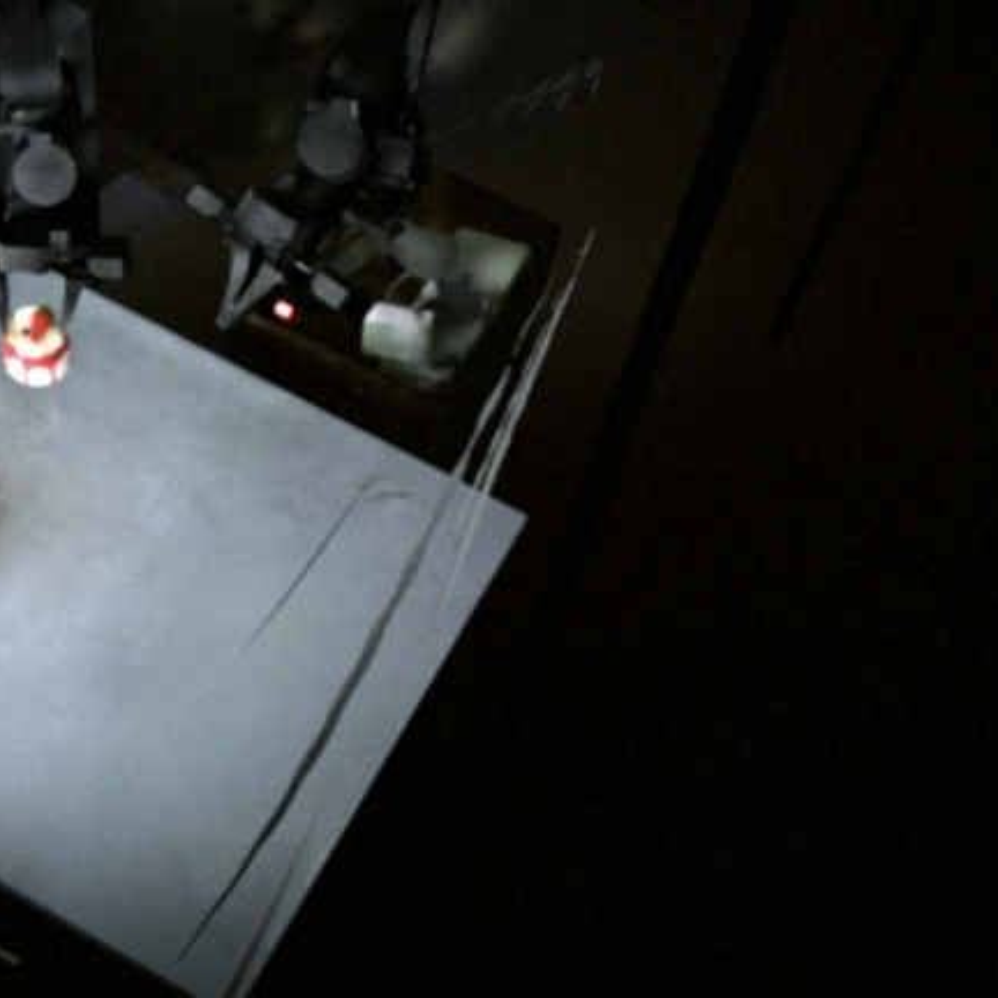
- Checking: how far is the strawberry cake located at (33, 343) from my camera right now, in m? Round it.
- That's 2.0 m.
- Does the strawberry cake located at (33, 343) stretch wider than 0.2 m?
- No
